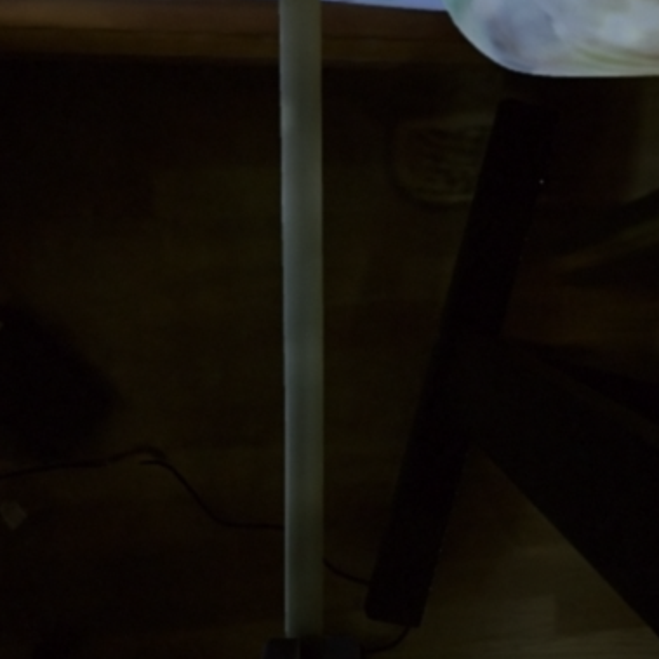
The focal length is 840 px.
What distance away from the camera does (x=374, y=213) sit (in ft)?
3.307

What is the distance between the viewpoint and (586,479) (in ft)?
1.873

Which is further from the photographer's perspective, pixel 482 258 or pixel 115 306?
pixel 115 306

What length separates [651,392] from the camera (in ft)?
3.026

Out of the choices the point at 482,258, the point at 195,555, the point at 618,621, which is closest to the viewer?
the point at 482,258

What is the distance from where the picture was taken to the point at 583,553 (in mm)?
553

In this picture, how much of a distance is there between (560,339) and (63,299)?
614mm

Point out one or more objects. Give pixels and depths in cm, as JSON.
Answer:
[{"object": "black box", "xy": [44, 388], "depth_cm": 97.2}]

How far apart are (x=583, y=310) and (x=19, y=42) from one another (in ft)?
2.559

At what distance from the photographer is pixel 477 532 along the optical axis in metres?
1.099

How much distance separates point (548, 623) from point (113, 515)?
0.587 metres

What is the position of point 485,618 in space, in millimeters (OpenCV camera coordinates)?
(206, 379, 1122)

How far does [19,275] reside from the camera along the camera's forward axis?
0.973 m

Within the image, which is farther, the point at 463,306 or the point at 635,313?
the point at 635,313

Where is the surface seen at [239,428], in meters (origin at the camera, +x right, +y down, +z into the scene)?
(-0.111, 0.121, 1.037)

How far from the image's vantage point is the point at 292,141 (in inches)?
5.72

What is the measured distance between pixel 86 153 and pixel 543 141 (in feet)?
1.702

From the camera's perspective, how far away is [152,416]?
1.021 metres
